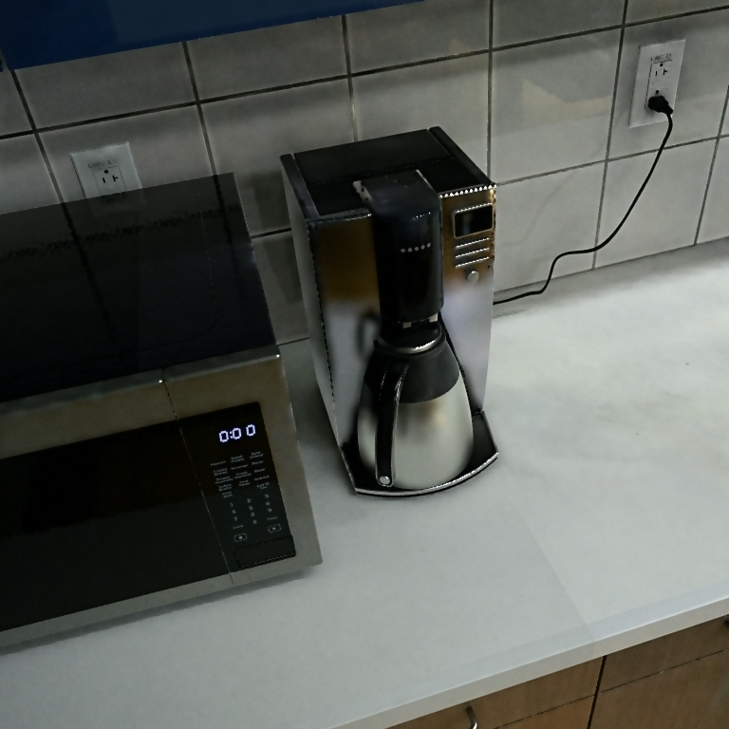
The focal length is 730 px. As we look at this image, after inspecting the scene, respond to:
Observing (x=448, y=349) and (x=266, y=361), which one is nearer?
(x=266, y=361)

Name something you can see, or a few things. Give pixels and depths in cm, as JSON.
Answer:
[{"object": "coffee maker", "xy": [425, 259], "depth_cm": 76.0}, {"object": "socket", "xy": [659, 74], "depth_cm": 108.0}, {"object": "black power cord", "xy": [503, 301], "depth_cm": 117.5}, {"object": "steel coffee carafe", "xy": [419, 415], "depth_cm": 84.6}]

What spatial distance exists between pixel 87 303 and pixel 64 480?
179 mm

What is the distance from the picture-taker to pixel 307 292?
3.053 feet

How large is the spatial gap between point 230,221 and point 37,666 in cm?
53.0

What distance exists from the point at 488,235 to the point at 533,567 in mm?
377

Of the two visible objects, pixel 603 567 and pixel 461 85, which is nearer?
pixel 603 567

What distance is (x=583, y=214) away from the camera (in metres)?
1.203

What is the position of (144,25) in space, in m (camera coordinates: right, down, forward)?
(-0.161, -0.248, 0.531)

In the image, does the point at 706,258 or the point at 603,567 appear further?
the point at 706,258

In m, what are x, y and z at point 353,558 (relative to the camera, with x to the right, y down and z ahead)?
(-0.013, 0.228, 0.853)

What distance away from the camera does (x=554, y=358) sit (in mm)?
1104

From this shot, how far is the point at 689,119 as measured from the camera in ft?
3.775

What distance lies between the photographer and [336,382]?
0.884 metres

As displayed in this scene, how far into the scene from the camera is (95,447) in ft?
2.105

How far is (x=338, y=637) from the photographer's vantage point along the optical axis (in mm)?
777

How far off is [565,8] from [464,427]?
0.591 metres

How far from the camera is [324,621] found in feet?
2.602
